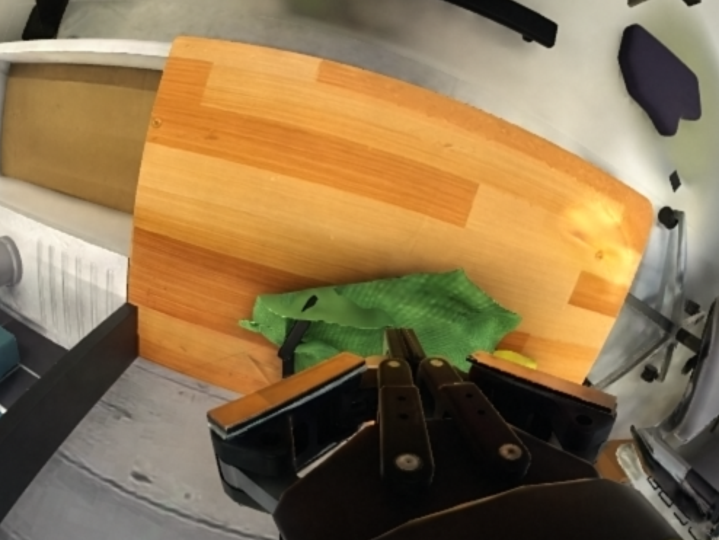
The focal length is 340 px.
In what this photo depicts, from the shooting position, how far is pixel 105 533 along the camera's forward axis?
10.4 centimetres

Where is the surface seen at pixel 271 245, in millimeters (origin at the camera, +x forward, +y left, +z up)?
(215, 56, 16)

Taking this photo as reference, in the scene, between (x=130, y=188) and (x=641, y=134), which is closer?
(x=130, y=188)

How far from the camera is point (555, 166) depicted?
0.204 metres

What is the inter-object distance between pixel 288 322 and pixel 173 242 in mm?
98

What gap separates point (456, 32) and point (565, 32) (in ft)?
1.077

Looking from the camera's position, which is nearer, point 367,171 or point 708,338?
point 367,171

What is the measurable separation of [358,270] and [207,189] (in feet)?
0.367

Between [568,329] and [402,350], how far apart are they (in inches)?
7.21

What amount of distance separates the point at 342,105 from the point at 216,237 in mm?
117

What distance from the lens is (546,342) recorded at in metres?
0.245

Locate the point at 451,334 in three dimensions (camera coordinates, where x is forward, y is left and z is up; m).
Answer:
(0.188, -0.052, -0.037)

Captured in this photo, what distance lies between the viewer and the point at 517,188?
0.208m

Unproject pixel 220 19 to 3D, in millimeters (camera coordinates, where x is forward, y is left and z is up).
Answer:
(621, 335, 595)

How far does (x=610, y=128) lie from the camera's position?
28.43 inches

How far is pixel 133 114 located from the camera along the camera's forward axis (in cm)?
25.8

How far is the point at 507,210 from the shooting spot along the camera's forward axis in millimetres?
212

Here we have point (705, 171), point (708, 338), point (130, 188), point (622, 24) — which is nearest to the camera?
point (130, 188)

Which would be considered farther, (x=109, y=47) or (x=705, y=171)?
(x=705, y=171)

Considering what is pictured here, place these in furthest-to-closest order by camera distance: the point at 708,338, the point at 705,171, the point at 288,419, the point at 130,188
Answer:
the point at 705,171 → the point at 708,338 → the point at 130,188 → the point at 288,419

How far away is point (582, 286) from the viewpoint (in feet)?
0.760

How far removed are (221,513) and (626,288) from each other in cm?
34.1

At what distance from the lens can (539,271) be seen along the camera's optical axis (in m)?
0.226
